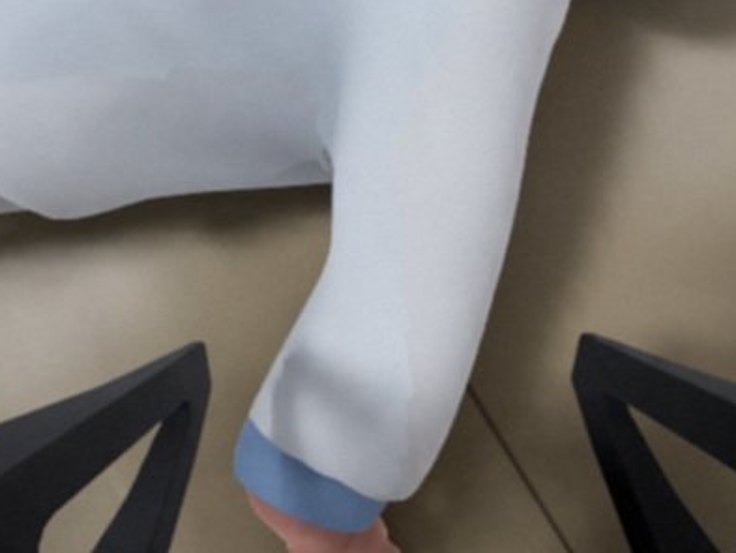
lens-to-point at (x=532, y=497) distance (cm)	18.9
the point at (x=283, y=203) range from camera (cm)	19.2
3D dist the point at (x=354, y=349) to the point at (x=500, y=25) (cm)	8.4
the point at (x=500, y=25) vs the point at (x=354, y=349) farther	point at (x=354, y=349)
